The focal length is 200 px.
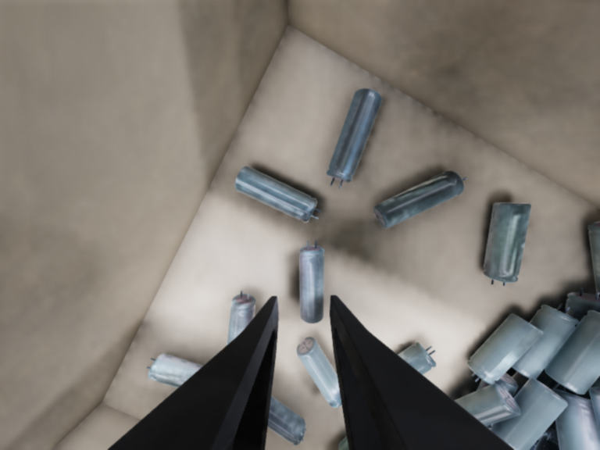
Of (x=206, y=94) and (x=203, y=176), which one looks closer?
(x=206, y=94)

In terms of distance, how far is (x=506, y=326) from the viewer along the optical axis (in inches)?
4.45

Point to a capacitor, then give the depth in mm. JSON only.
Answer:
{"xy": [315, 289], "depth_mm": 104}

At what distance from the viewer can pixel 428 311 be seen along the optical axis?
12.0 centimetres

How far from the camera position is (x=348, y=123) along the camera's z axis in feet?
0.30

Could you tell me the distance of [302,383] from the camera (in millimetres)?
130

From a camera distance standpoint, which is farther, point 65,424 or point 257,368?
point 65,424

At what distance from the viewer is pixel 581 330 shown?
3.96 inches

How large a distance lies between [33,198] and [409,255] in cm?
14.0

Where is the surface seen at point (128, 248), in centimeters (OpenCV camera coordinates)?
(-6.5, 0.9, 7.5)

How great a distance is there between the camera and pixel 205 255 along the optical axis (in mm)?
116

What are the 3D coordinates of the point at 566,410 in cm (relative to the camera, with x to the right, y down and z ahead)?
(13.5, 9.4, 10.1)

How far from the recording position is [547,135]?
3.24 inches

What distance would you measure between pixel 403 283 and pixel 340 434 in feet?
0.38

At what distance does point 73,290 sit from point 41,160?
0.05 m

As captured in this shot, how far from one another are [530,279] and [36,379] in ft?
0.76

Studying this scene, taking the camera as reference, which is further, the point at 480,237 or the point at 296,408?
the point at 296,408

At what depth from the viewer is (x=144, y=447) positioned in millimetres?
34
